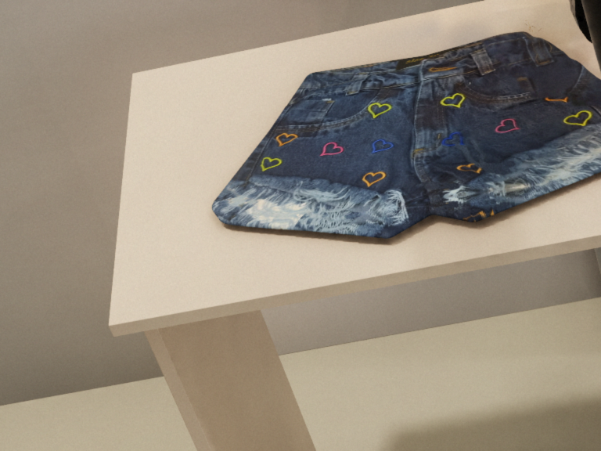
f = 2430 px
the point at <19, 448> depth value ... 11.8 feet
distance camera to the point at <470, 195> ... 8.5 feet
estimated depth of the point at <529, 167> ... 8.5 feet
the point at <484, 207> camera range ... 8.4 feet
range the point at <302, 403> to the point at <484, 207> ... 3.3 feet
